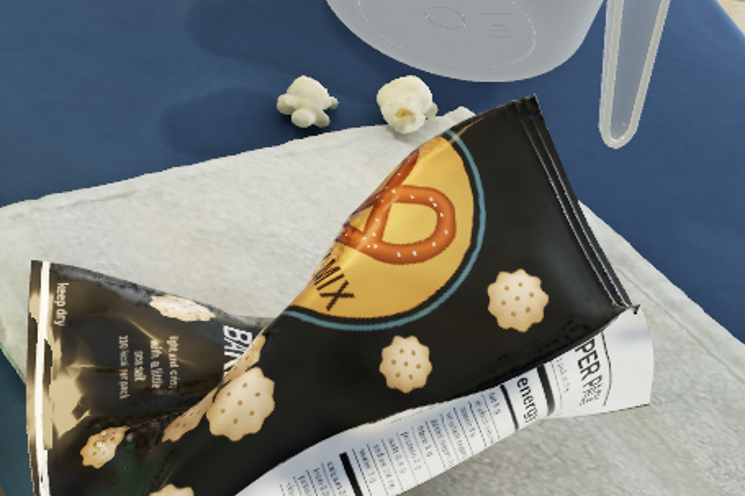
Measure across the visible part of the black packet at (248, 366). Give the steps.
True size ≈ 16.6 cm
Edges: (28, 440), (602, 249)
Apparent size = sqrt((602 - 28)^2 + (440 - 249)^2) = 605 px
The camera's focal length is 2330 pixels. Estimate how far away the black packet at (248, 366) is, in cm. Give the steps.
Distance = focal length * true size / apparent size = 2330 * 16.6 / 605 = 63.9 cm
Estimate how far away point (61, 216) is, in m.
0.73
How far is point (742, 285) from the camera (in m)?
0.80
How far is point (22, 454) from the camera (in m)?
0.68
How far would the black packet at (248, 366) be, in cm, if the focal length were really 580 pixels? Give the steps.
Distance = focal length * true size / apparent size = 580 * 16.6 / 605 = 15.9 cm
